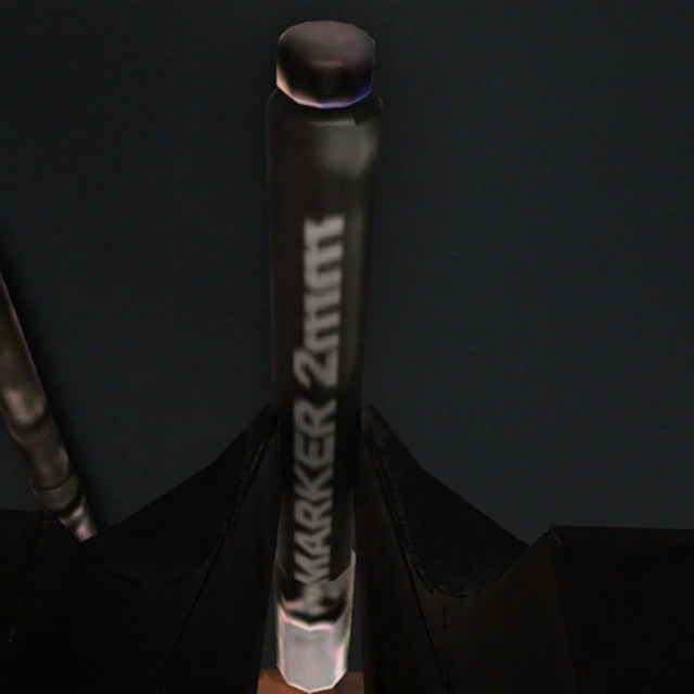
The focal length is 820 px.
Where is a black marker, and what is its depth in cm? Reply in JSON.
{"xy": [319, 440], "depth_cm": 13.5}
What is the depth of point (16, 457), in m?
0.19
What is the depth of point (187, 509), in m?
0.09
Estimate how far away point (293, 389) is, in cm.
13.0
